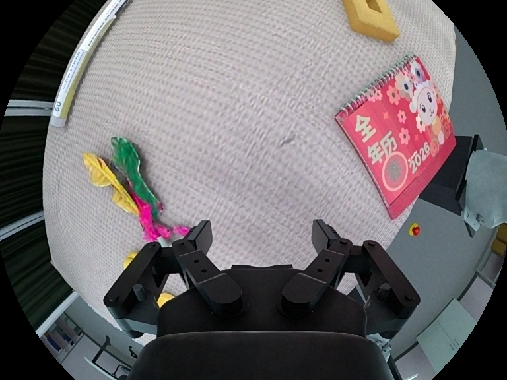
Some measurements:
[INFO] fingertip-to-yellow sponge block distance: 29.0cm
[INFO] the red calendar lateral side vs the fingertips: right
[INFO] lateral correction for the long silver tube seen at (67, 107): left
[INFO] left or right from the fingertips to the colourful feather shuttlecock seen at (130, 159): left
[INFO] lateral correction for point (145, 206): left
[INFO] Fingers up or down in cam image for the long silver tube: up
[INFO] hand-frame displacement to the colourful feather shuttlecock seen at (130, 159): 17.1cm to the left, 6.1cm up, 5.2cm forward
